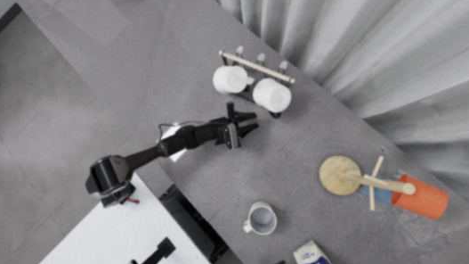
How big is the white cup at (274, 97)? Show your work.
Physical span ~ 11.9 cm
Edges: (258, 83), (285, 107)
Span in pixels = sqrt((285 - 258)**2 + (107 - 83)**2) = 36 px
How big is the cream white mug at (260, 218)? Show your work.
Physical span ~ 9.7 cm
Edges: (258, 233), (263, 201)
Span in pixels = sqrt((263 - 258)**2 + (233 - 201)**2) = 32 px
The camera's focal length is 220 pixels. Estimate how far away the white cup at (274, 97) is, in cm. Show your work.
Depth = focal length * physical span / span in pixels = 220 * 11.9 / 36 = 72.7 cm
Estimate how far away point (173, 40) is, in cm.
95.4
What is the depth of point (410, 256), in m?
0.681
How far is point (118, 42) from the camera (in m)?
1.004
